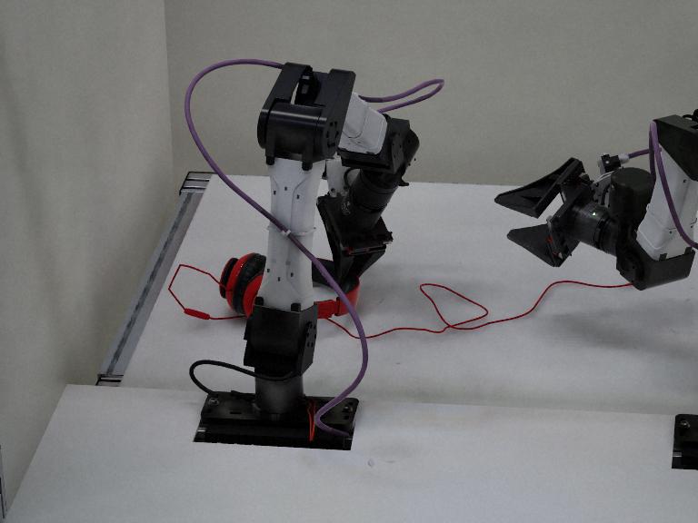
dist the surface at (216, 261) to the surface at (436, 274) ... 0.33 meters
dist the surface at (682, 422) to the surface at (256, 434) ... 0.55 meters
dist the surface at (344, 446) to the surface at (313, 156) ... 0.38 meters
